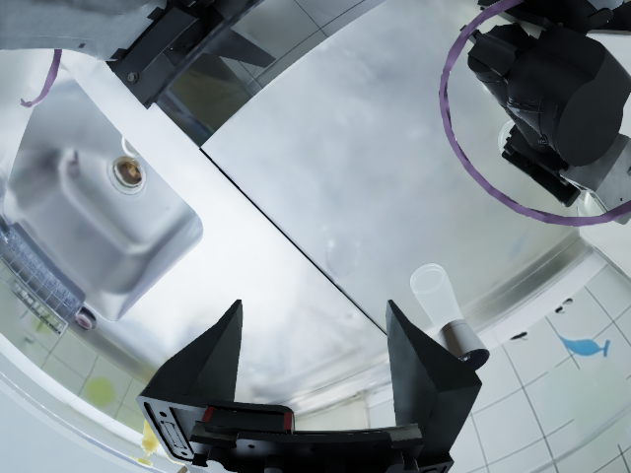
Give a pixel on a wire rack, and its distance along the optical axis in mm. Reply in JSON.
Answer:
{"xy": [28, 245], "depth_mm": 393}

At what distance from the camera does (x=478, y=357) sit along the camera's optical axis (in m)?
0.32

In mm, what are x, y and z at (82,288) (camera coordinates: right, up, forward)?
(-510, -113, 483)

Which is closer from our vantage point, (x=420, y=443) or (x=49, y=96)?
(x=420, y=443)

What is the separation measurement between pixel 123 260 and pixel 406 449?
0.74m

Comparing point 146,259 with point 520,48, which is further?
point 146,259

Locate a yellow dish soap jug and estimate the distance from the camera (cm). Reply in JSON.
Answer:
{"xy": [151, 439], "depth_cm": 41.0}

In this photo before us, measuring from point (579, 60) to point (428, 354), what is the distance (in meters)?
0.17

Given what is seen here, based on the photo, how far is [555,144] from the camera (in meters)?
0.11

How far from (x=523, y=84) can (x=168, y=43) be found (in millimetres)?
257

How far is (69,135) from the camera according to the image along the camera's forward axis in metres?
0.43

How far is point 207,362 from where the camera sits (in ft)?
0.36

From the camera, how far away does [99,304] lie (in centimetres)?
50.2

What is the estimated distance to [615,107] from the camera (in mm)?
85

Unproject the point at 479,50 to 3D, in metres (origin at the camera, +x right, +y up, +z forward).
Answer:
(0.125, 0.141, 0.164)

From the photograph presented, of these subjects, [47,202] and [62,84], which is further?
[47,202]

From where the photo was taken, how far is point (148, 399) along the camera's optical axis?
84mm

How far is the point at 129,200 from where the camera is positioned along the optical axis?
571mm

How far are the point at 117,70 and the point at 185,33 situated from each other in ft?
0.35
